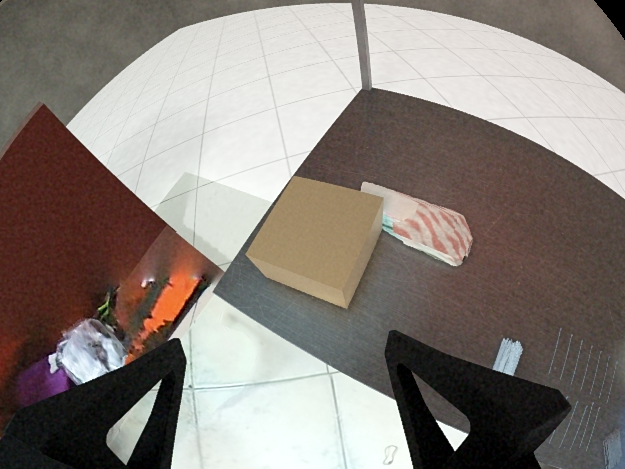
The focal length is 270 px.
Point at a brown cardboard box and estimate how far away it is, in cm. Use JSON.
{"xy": [346, 225], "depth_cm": 50.1}
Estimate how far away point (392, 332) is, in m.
0.106
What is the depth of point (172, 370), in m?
0.094
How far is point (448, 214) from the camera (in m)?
0.527
